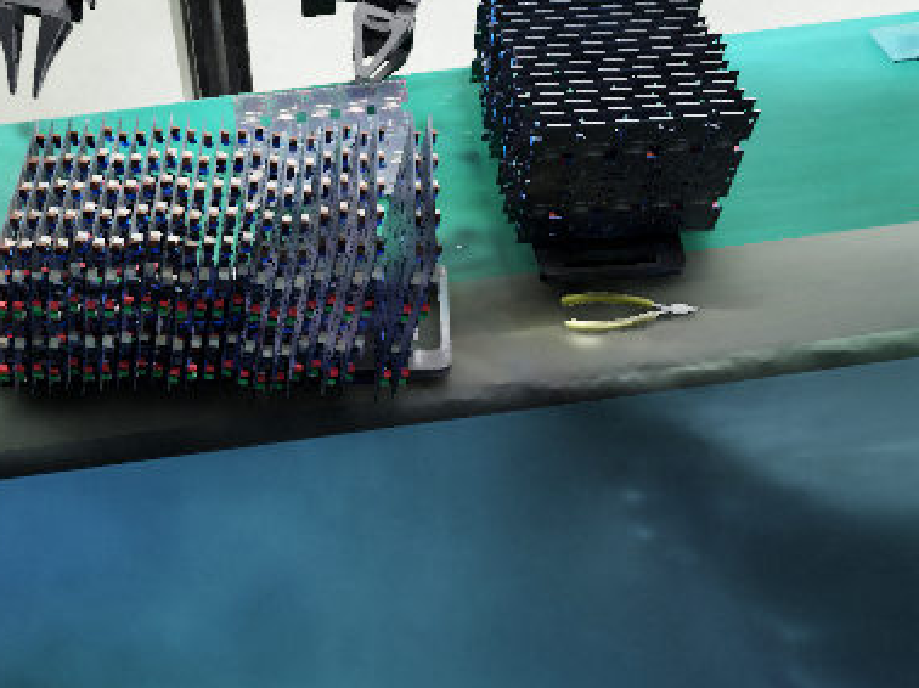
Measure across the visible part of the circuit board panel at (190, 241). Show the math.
Physical size ~ 24.3 cm
Edge pixels: (168, 388), (208, 133)
Size in the image = sqrt((208 - 168)**2 + (388 - 133)**2) = 258 px
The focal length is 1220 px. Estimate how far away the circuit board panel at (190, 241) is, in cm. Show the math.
Distance = focal length * physical size / size in the image = 1220 * 24.3 / 258 = 114.9 cm
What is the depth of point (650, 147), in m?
1.149
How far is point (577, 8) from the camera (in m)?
1.221
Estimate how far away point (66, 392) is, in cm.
116.6
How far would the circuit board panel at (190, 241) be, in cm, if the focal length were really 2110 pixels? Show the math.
Distance = focal length * physical size / size in the image = 2110 * 24.3 / 258 = 198.7 cm
